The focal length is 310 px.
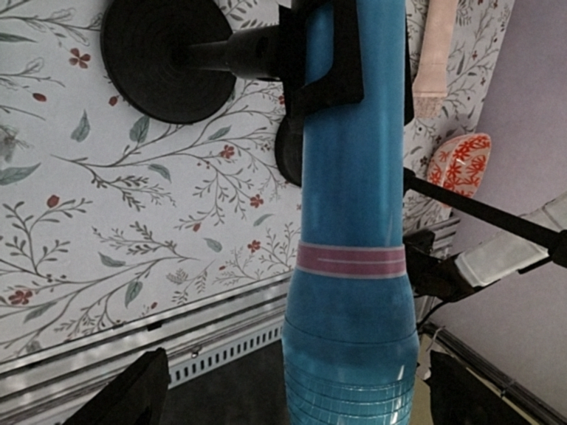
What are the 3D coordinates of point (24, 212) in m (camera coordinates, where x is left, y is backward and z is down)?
(0.216, -0.258, 0.000)

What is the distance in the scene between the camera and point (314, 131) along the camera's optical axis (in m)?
0.098

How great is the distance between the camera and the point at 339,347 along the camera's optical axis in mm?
86

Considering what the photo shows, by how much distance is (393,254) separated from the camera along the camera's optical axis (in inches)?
3.65

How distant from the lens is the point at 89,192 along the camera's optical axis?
278 mm

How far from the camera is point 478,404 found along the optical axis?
0.231ft

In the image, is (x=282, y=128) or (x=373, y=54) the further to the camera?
(x=282, y=128)

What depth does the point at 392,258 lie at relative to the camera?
9.2cm

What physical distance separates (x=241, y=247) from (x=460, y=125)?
0.458m

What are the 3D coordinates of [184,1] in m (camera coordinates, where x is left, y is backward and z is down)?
(0.080, -0.247, -0.170)

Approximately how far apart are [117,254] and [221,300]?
15.6 centimetres

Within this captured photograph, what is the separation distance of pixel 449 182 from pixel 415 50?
0.271 meters

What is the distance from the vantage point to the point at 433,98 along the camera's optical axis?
42.3 centimetres

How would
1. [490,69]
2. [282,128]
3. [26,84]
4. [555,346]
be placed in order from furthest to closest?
[555,346]
[490,69]
[282,128]
[26,84]

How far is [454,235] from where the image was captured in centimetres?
71.9

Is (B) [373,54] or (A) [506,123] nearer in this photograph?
(B) [373,54]

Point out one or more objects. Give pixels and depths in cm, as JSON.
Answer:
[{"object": "beige microphone", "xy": [444, 25], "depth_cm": 39.4}, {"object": "black stand", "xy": [184, 82], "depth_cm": 26.8}]

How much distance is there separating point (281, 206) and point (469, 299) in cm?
56.7
